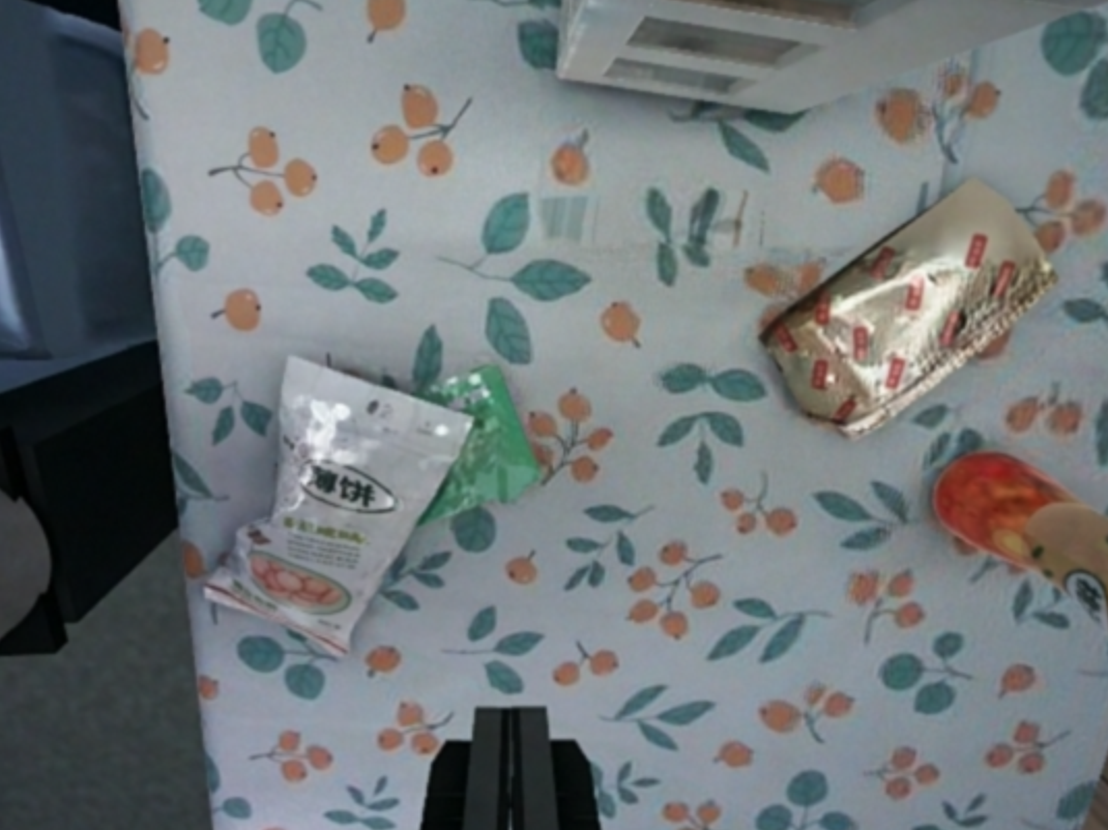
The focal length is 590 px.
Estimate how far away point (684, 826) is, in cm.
49.4
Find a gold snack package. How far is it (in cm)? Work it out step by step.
Position in the image: (879, 321)
Endpoints: (864, 250), (953, 370)
Span in the image = √((953 - 864)² + (370 - 250)²) = 149 px
Actual span ≈ 9.2 cm
Distance from the camera = focal length · actual span / span in the image = 590 · 9.2 / 149 = 36.4 cm
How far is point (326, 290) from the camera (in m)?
0.379
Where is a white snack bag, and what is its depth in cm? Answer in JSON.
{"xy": [361, 443], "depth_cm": 36.2}
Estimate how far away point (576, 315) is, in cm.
38.6
